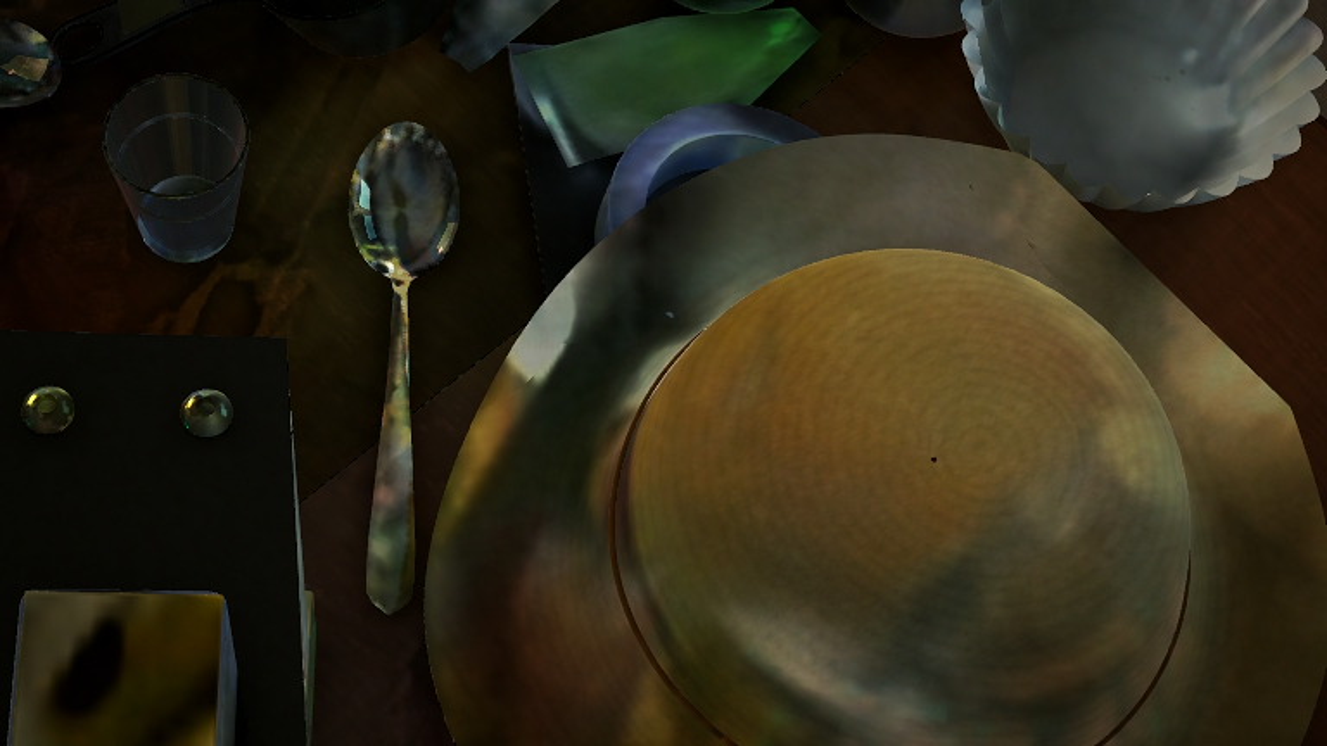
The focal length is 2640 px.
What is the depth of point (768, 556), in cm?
83.5
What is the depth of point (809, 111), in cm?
105.1
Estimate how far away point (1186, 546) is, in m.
0.871
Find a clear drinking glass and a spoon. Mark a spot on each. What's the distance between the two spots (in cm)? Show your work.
Clear drinking glass: at (190, 118), depth ~ 97.5 cm
Spoon: at (410, 211), depth ~ 101.1 cm
Difference across the image ~ 8.4 cm
Depth difference = 101.1 - 97.5 = 3.6 cm
Total distance = sqrt(difference across the image**2 + depth difference**2) = sqrt(8.4**2 + 3.6**2) = 9.1 cm
